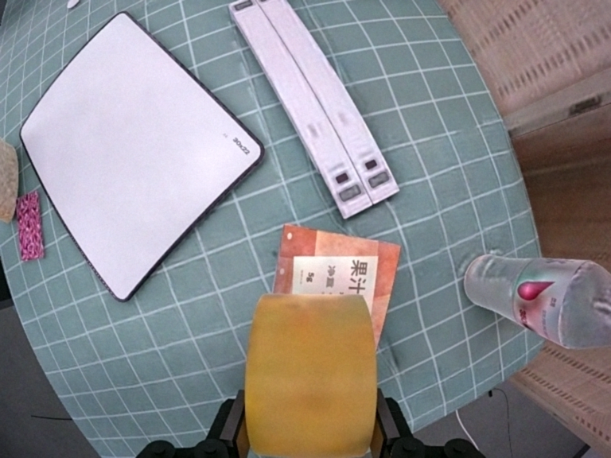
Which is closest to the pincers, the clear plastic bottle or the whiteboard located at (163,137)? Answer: Go with the clear plastic bottle.
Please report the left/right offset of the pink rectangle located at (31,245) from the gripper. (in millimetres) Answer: Probably 356 millimeters left.
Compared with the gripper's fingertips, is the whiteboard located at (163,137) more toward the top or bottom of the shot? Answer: The whiteboard located at (163,137) is closer to the top edge than the gripper's fingertips.
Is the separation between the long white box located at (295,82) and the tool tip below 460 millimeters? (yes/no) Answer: yes
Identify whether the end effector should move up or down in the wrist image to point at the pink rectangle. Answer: Up, as the camera sees it.
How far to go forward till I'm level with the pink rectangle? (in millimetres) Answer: 132 millimeters from the fingertips.
